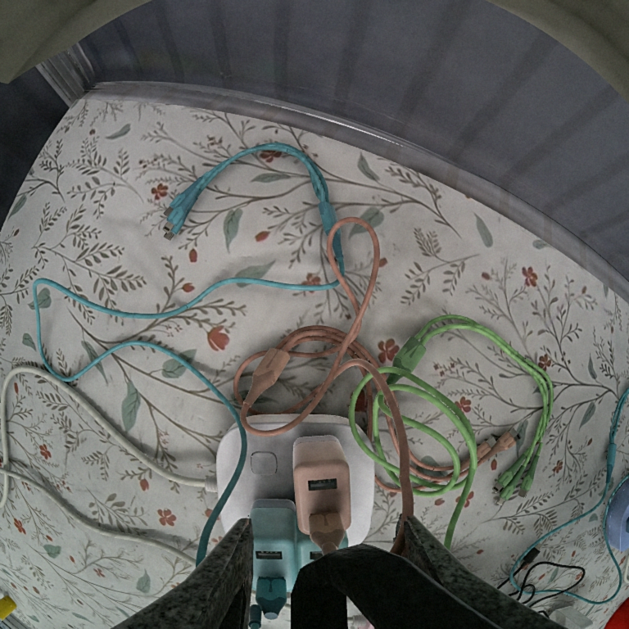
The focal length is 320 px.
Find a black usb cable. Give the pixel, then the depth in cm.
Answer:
(571, 567), 17.8 cm

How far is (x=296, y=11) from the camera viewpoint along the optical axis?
0.499ft

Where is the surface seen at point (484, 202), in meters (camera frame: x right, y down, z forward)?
(0.149, -0.098, 0.239)

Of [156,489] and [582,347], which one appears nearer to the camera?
[156,489]

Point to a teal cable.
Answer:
(216, 391)

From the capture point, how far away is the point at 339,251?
208 mm

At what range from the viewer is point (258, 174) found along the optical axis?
225 mm

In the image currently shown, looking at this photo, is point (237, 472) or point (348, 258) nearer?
point (237, 472)

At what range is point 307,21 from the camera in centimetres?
15.9

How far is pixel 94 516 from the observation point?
18.9 centimetres

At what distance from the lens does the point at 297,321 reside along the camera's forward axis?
215 mm

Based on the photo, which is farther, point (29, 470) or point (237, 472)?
point (29, 470)

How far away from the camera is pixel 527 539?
0.205 metres

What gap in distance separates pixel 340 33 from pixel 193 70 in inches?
6.05

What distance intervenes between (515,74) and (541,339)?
0.689 feet

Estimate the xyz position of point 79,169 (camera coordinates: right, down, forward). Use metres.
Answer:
(-0.219, -0.135, 0.218)

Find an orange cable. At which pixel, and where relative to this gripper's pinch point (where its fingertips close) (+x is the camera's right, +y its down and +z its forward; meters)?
(273, 360), offset (-0.029, -0.037, 0.116)

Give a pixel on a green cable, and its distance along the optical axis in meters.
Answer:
(409,351), 0.193 meters

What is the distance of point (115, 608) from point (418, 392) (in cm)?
36.4

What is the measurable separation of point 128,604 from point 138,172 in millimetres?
404

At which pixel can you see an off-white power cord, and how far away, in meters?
(145, 540), 0.183 meters

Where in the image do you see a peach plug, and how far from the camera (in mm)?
(315,463), 133 mm

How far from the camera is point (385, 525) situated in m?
0.203
